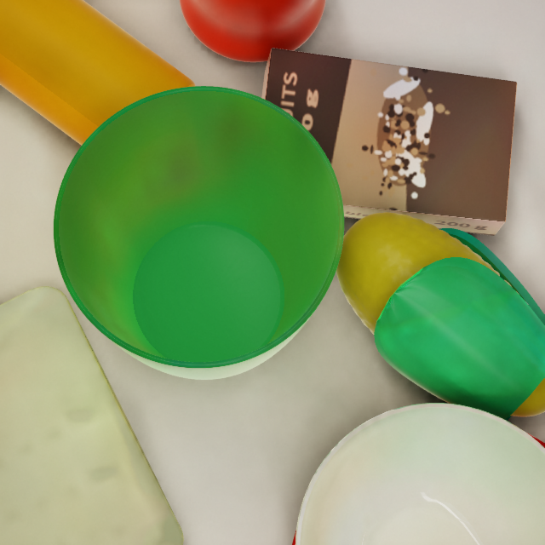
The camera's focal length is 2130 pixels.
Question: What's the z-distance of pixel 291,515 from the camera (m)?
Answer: 0.625

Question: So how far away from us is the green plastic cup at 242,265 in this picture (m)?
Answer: 0.640

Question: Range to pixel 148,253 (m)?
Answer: 0.639

